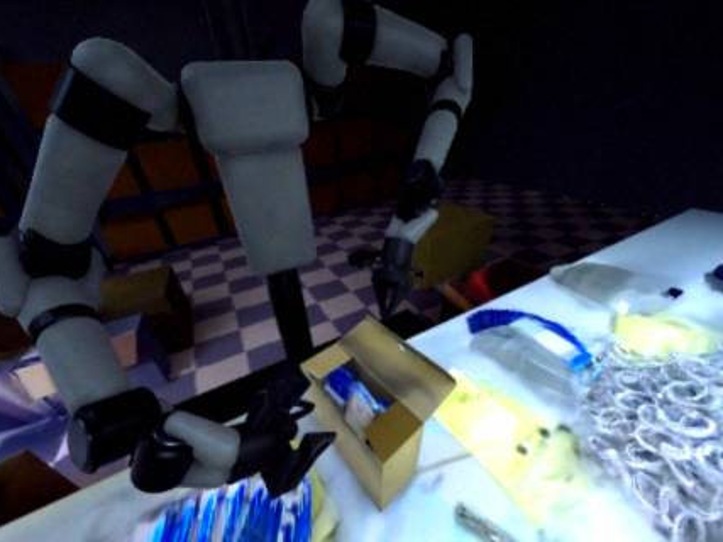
point (x=82, y=149) depth estimate: 12 inches
depth to the yellow sheet at (x=469, y=403): 23 inches
Distance (the brown carton at (x=154, y=297), point (x=681, y=427)): 77 inches
point (x=681, y=427)/the brown carton at (x=154, y=297) farther from lens: the brown carton at (x=154, y=297)
closest between point (x=49, y=276) and the pale yellow paper at (x=634, y=331): point (x=49, y=276)
line length the pale yellow paper at (x=634, y=331) to the yellow sheet at (x=469, y=403): 21 inches
more remote of point (x=325, y=483) and point (x=112, y=319): point (x=112, y=319)
